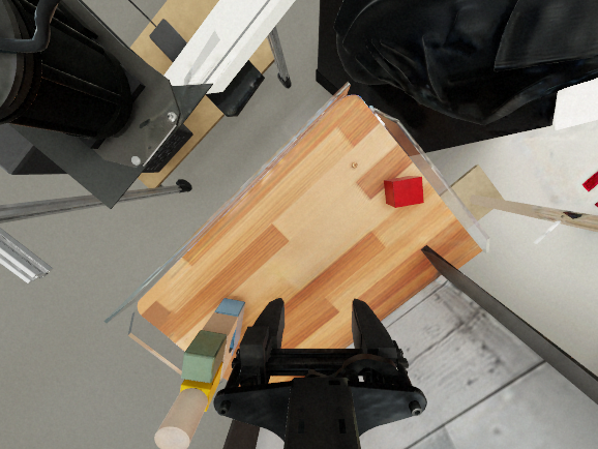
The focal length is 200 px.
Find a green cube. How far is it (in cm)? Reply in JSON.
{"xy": [208, 349], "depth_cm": 19.3}
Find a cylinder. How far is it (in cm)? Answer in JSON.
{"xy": [189, 417], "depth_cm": 17.2}
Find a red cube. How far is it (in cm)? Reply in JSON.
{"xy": [394, 188], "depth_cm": 21.3}
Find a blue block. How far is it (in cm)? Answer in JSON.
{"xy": [233, 308], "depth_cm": 25.4}
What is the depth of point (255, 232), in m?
0.253
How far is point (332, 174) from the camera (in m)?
0.238
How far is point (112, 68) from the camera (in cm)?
18.4
